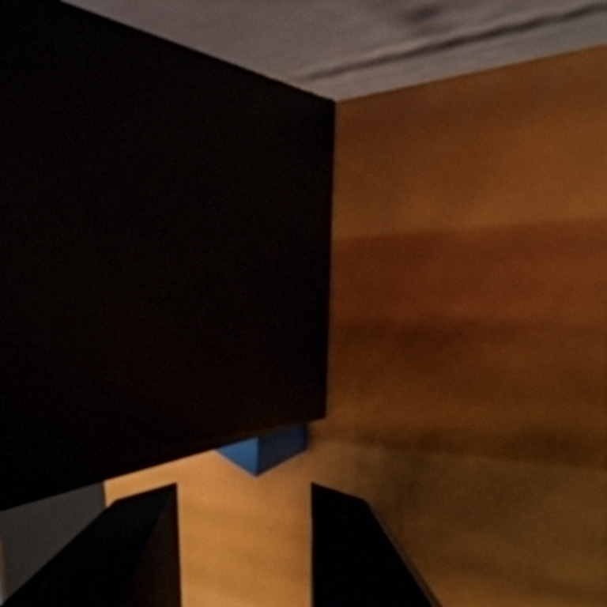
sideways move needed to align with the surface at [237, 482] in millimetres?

3 mm left.

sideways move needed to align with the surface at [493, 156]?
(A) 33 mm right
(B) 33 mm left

(A)

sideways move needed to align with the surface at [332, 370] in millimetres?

13 mm right.

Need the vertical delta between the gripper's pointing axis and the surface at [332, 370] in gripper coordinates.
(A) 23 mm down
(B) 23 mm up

(B)

